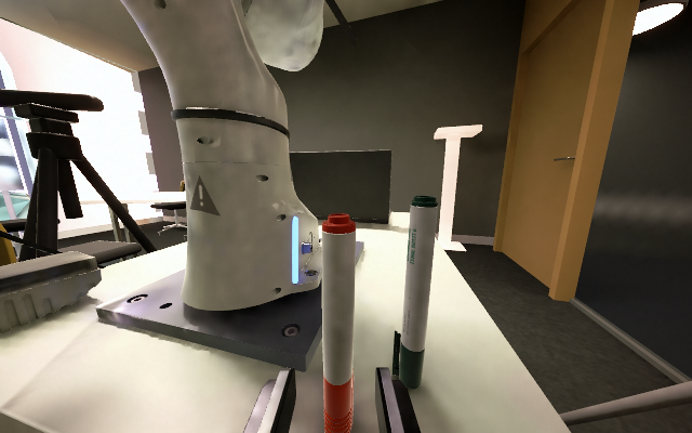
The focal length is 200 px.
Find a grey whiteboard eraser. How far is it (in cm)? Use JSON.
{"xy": [42, 277], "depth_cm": 21.6}
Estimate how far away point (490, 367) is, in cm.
16.8
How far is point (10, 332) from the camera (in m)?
0.201
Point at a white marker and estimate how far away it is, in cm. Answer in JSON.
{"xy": [342, 335], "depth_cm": 10.4}
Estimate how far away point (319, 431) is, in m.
0.125
